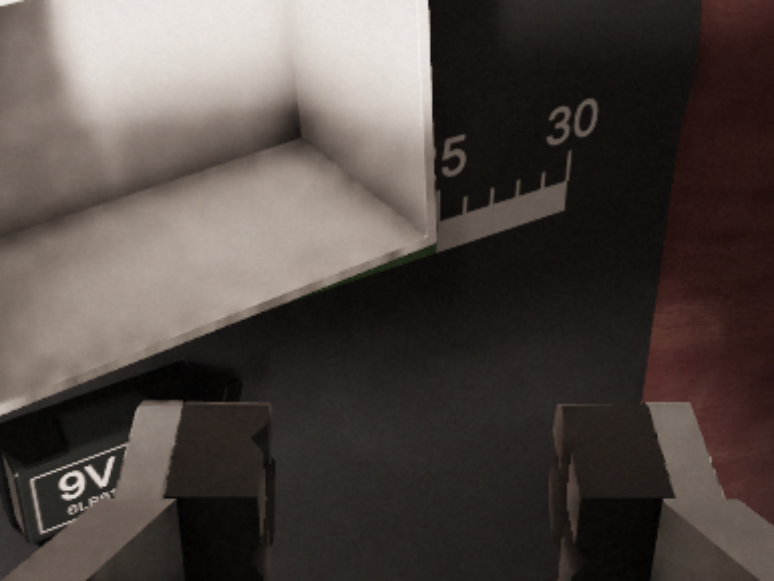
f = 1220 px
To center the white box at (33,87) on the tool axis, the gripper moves 8 centimetres left and 2 centimetres down.
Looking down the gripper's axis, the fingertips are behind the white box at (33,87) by 15 centimetres.
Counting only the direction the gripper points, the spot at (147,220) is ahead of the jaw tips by 14 centimetres.
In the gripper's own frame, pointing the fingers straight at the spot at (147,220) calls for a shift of 6 centimetres left and 6 centimetres down.
